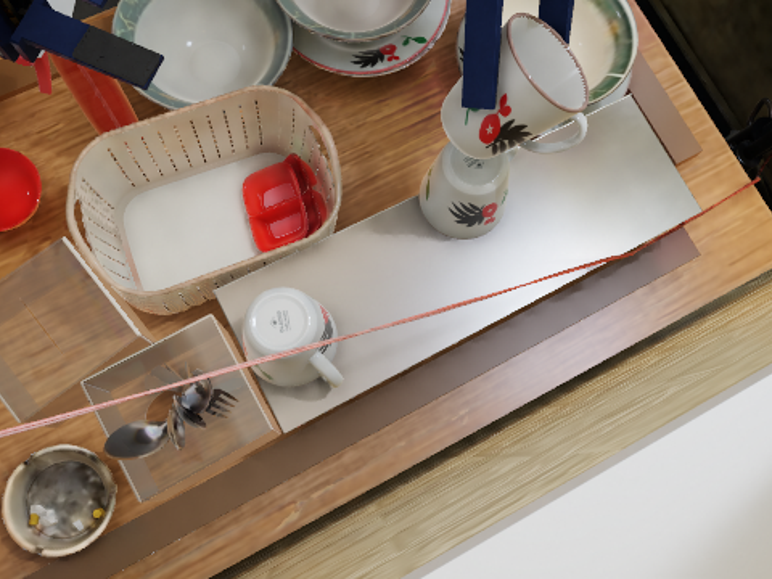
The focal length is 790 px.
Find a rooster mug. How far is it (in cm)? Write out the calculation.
Location: (554, 69)
Edge pixels: (480, 158), (570, 48)
Span in the image = sqrt((570 - 480)^2 + (158 - 48)^2) = 142 px
Real span: about 10.6 cm
Distance = focal length * real span / span in the image = 790 * 10.6 / 142 = 59.0 cm
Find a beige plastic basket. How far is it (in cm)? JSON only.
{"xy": [174, 246], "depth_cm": 79.8}
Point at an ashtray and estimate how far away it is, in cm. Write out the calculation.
Location: (50, 473)
Edge pixels: (1, 500), (115, 500)
Span in the image = 115 - 1 = 114 px
Real span: about 9.9 cm
Distance = focal length * real span / span in the image = 790 * 9.9 / 114 = 68.6 cm
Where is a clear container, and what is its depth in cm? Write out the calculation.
Location: (66, 287)
Edge pixels: (1, 277), (79, 381)
Span in the image = sqrt((79 - 1)^2 + (381 - 277)^2) = 130 px
Real span: about 11.7 cm
Distance = focal length * real span / span in the image = 790 * 11.7 / 130 = 71.1 cm
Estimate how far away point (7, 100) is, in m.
0.818
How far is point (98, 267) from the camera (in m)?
0.676
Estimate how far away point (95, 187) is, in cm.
74.3
